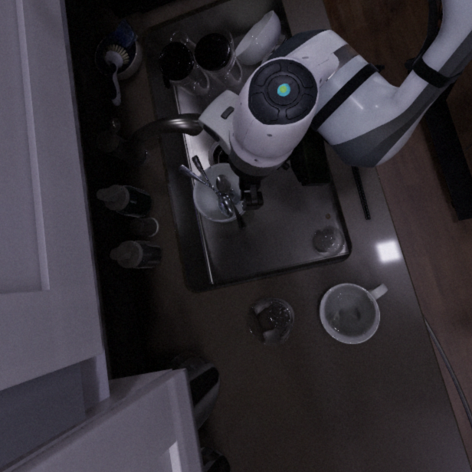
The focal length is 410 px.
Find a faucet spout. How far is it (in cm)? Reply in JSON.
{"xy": [129, 152], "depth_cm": 95.3}
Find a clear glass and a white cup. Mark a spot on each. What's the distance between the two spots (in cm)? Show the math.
Clear glass: pixel (274, 326), depth ≈ 86.6 cm
White cup: pixel (342, 317), depth ≈ 81.0 cm
Gap in the image plane ≈ 13.5 cm
Depth gap = 86.6 - 81.0 = 5.6 cm
Straight-line distance = √(gap in the image plane² + depth gap²) = √(13.5² + 5.6²) = 14.6 cm
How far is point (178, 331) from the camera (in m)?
0.939
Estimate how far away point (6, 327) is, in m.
0.258
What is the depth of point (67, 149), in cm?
37.2
